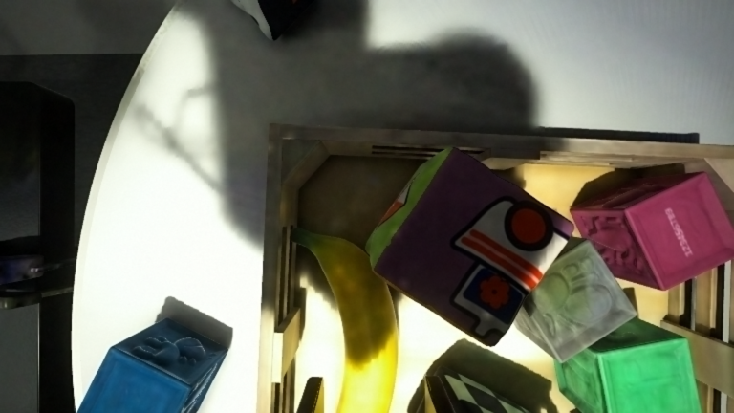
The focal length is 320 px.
the banana near (366,384) depth (from camera) (centimetres): 20
the pink block near (659,246) depth (from camera) (centimetres): 19
pixel (576,214) depth (from camera) (centimetres): 23
pixel (654,254) depth (from camera) (centimetres): 19
pixel (225,254) depth (from camera) (centimetres): 24
pixel (426,206) depth (from camera) (centimetres): 16
